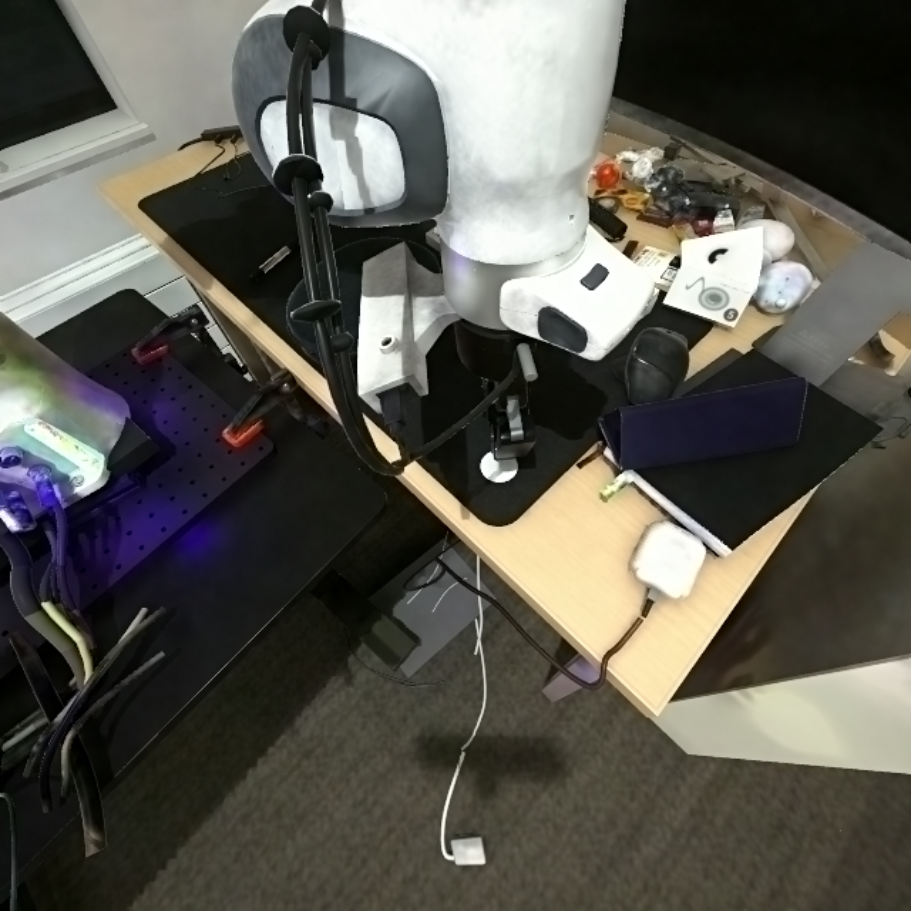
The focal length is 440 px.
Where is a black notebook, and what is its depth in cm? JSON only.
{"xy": [745, 493], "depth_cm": 38.5}
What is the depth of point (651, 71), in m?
0.601
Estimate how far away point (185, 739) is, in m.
0.991
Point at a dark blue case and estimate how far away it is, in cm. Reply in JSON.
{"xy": [665, 439], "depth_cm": 39.0}
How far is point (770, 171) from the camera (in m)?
0.532
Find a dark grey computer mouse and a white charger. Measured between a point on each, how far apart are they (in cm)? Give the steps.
Dark grey computer mouse: pixel (649, 377), depth ≈ 45.2 cm
White charger: pixel (665, 555), depth ≈ 36.7 cm
Difference across the image ≈ 16.5 cm
Depth difference = 45.2 - 36.7 = 8.5 cm
Distance = sqrt(difference across the image^2 + depth difference^2) = sqrt(16.5^2 + 8.5^2) = 18.6 cm
